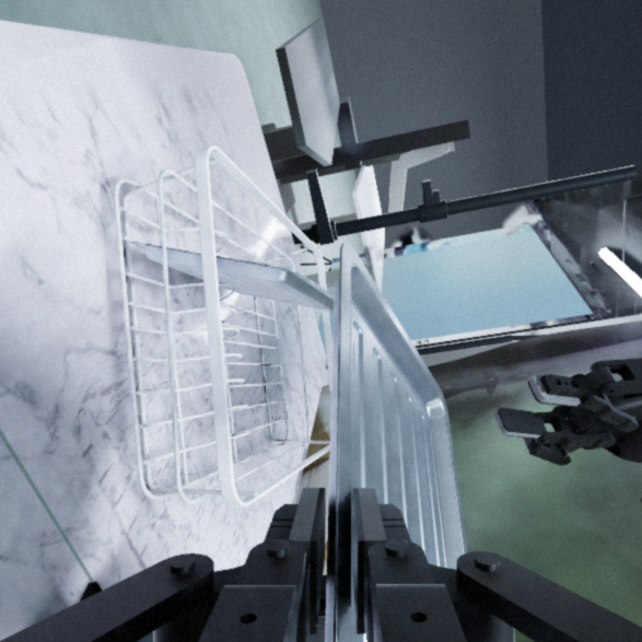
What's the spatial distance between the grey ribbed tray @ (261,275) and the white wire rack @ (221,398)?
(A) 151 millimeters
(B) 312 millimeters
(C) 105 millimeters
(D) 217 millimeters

C

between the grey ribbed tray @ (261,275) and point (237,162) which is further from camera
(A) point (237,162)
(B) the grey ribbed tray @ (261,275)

A

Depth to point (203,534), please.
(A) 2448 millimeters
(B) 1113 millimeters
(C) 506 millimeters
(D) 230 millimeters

C

